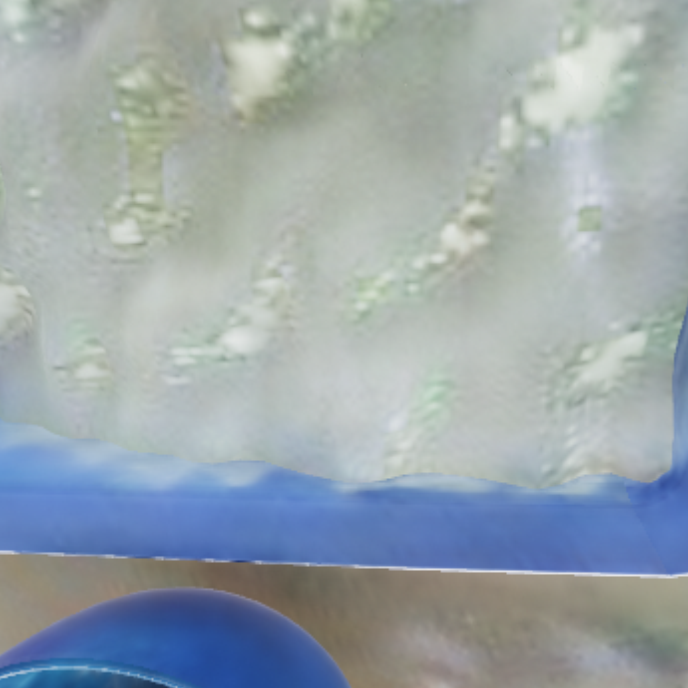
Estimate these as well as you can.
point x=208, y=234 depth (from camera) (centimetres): 14.2
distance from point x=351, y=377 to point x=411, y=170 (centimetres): 3.3
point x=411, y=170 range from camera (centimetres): 12.9
